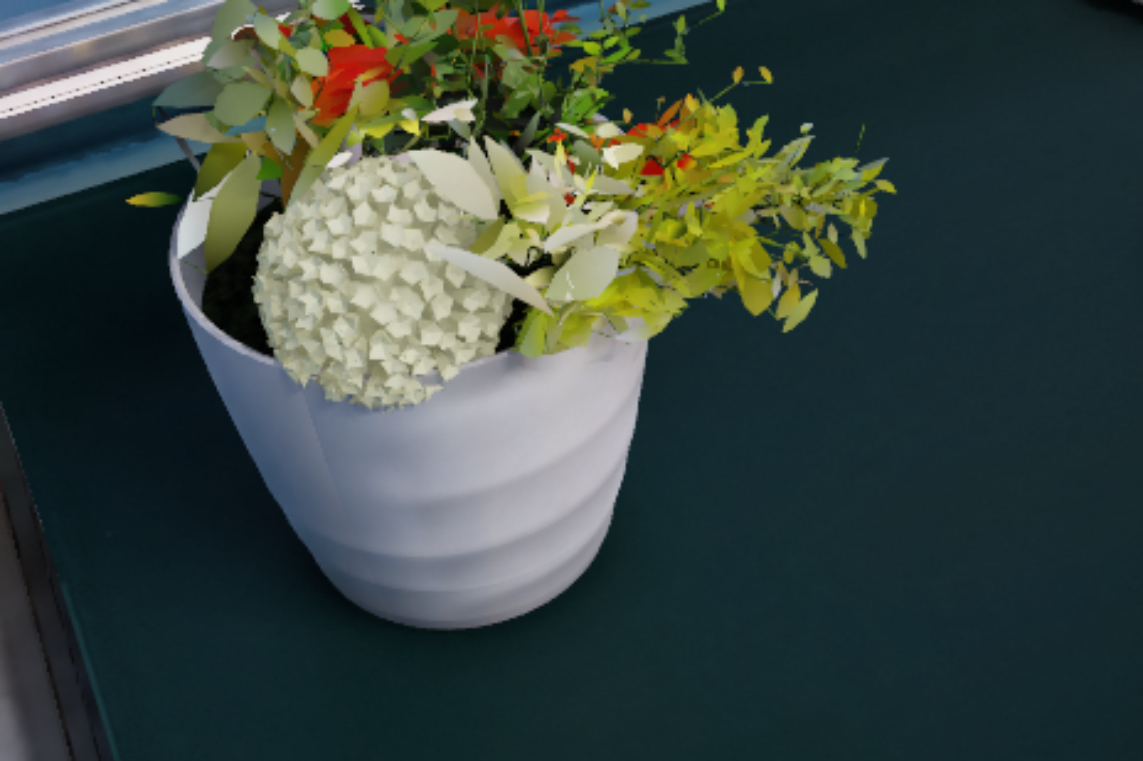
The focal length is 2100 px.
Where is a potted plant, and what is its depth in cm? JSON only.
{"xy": [360, 252], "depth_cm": 49.6}
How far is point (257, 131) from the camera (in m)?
0.532
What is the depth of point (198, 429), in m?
0.673
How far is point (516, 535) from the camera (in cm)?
55.4
